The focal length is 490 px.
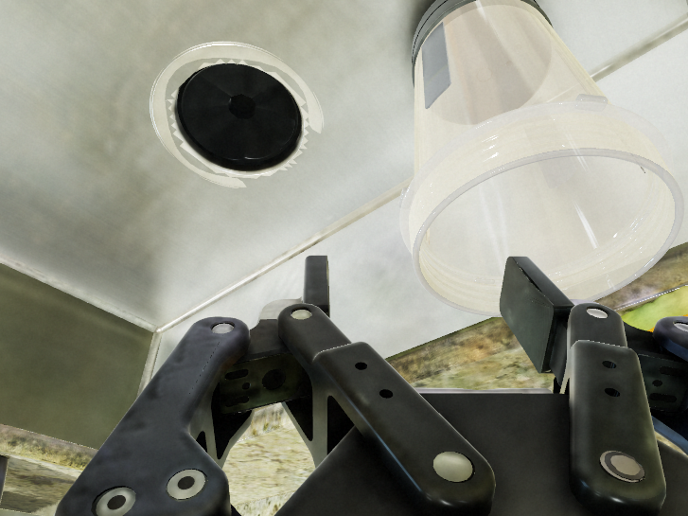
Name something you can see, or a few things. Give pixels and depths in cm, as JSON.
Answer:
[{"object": "clear cup", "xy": [595, 210], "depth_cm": 22.5}]

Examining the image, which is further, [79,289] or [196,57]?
[79,289]

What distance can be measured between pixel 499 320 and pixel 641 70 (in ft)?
0.547

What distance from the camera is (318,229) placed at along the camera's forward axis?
40.6 centimetres

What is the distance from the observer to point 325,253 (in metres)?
0.397

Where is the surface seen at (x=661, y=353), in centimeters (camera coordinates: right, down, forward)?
(7.6, 2.3, 11.7)

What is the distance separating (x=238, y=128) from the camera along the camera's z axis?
35.9 cm

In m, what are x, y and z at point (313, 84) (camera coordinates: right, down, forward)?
(-0.019, -0.111, 0.312)

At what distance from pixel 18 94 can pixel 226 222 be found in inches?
6.50

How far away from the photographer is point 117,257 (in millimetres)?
433

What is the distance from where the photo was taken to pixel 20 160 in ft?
1.149

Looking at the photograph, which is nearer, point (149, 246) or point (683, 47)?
point (683, 47)

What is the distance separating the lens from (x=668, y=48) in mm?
278

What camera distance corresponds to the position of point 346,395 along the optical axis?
8.7cm

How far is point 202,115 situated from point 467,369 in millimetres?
248

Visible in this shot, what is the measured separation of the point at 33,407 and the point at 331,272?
0.272 meters

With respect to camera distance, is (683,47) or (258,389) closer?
(258,389)

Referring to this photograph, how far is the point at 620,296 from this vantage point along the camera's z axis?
0.755 ft
